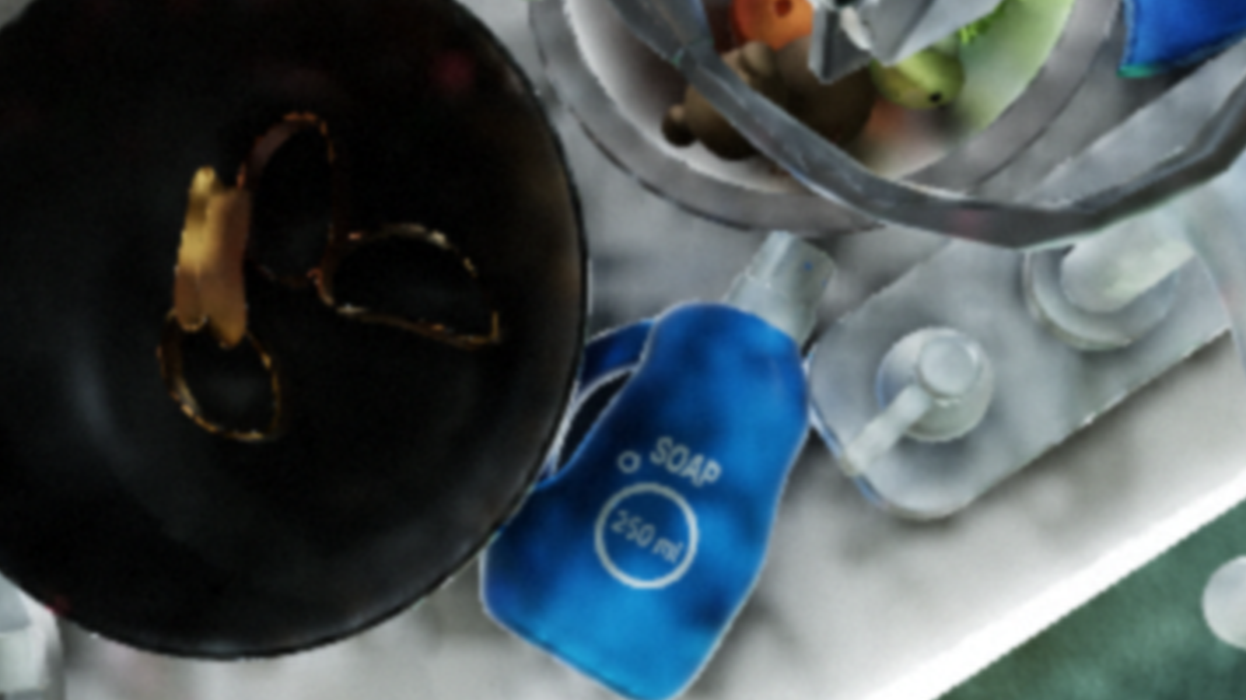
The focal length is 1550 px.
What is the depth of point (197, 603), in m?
0.393
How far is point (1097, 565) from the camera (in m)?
0.415
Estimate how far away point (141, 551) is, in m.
0.406
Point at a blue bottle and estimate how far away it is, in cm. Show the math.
Pixel: (666, 449)
Edge pixels: (570, 667), (745, 312)
Size in pixels = sqrt((745 - 570)^2 + (667 - 312)^2) = 396 px
Actual size: about 10.1 cm
Distance = focal length * actual size / size in pixels = 1550 * 10.1 / 396 = 39.5 cm
